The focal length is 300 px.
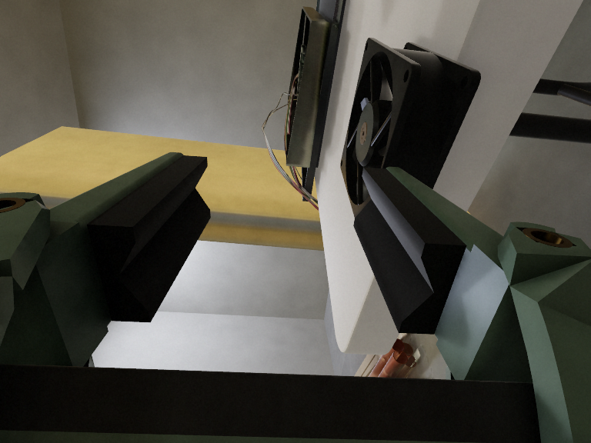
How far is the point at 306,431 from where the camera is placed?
0.071 feet

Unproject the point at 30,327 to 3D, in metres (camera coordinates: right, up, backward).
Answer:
(-0.038, -0.015, -0.043)

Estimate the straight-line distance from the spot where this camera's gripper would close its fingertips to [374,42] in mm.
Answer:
99

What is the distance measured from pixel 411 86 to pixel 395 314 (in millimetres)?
81

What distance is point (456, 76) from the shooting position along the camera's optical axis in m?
0.112

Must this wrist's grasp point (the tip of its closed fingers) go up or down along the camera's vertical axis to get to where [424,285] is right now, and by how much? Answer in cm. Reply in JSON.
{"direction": "down", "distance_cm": 2.4}

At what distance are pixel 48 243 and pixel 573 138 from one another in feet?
1.416

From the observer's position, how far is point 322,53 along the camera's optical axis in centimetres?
33.7

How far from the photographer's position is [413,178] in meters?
0.085

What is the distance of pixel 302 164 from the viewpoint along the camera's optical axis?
0.418 m

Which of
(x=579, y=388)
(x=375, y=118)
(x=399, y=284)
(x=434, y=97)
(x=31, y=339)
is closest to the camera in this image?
(x=579, y=388)

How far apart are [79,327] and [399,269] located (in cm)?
6.3

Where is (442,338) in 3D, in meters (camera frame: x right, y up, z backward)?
(0.029, -0.023, -0.059)

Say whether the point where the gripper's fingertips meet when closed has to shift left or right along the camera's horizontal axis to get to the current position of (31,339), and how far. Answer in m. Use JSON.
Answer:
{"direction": "left", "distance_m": 0.035}

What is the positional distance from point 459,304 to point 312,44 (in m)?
0.349

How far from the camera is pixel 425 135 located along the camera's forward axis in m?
0.118

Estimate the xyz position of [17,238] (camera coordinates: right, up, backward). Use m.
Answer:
(-0.032, -0.002, -0.034)

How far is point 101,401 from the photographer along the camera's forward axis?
0.023 metres

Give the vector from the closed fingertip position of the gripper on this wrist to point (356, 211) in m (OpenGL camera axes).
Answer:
(0.036, -0.005, -0.055)

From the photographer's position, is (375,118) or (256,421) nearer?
(256,421)

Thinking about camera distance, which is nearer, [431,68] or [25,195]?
[25,195]

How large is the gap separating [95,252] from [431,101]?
0.398ft

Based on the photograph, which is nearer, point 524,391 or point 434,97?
point 524,391

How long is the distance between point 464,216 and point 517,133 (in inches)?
12.83

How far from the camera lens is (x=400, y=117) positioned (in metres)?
0.111

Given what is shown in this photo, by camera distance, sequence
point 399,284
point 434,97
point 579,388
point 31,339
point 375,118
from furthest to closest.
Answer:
point 375,118, point 434,97, point 399,284, point 31,339, point 579,388

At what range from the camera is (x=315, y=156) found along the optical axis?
464 mm
